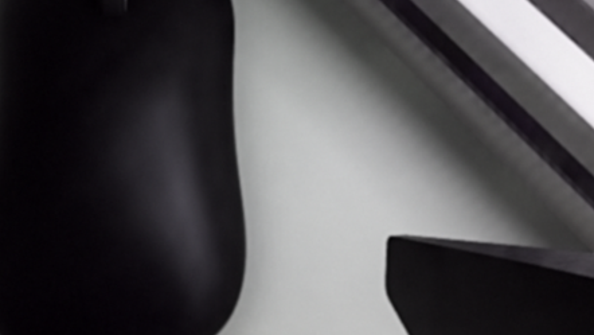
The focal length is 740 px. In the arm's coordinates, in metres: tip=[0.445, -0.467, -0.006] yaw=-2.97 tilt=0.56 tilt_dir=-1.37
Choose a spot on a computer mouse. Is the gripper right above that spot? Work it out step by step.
Computer mouse: pixel (81, 272)
Where the gripper would land: (124, 311)
Gap right in the picture ~ -0.009 m
Gap up in the picture ~ 0.008 m
Picture right, in the arm's axes = (cos(yaw), sin(yaw)) = (cos(-2.97), sin(-2.97)) = (-0.985, -0.171)
Picture up, in the arm's axes = (-sin(yaw), cos(yaw)) = (0.171, -0.985)
Move = gap right * picture right + gap up * picture up = -0.009 * (-0.985, -0.171) + 0.008 * (0.171, -0.985) = (0.010, -0.006) m
Target = tip + move = (0.445, -0.467) + (0.010, -0.006) = (0.455, -0.473) m
Length of the move = sqrt(0.010**2 + (-0.006)**2) = 0.012 m
Lined up (within 0.02 m)? 0.012 < 0.02, so yes
